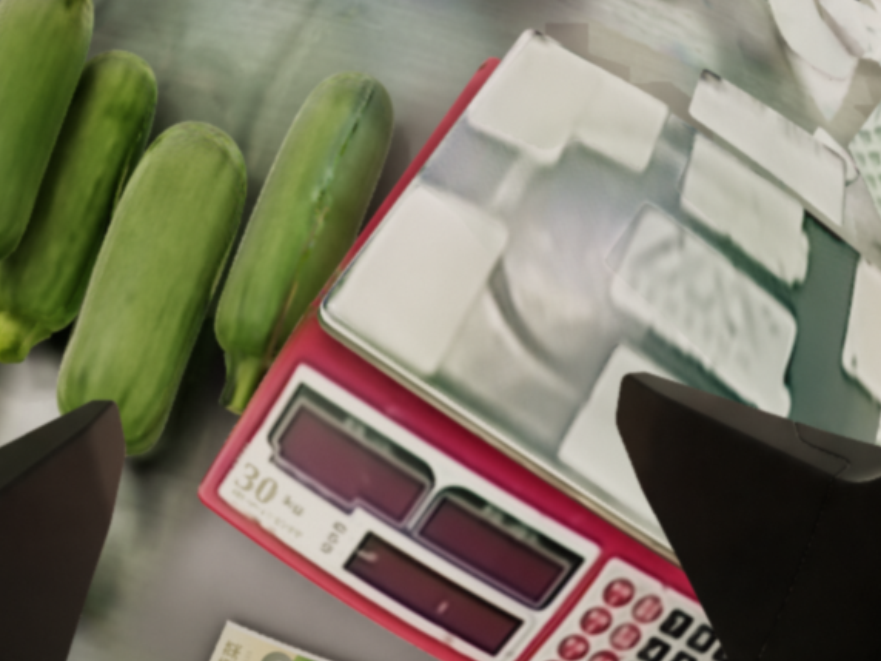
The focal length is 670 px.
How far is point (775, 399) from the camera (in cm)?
26.8
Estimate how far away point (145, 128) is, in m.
0.393
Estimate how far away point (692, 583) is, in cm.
8.4
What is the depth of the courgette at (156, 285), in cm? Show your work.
Real span ≈ 6.4 cm
Edges: (95, 262), (209, 305)
Apparent span = √((209 − 95)² + (305 − 262)²) = 122 px
Depth = focal length × real span / apparent span = 670 × 6.4 / 122 = 35.1 cm
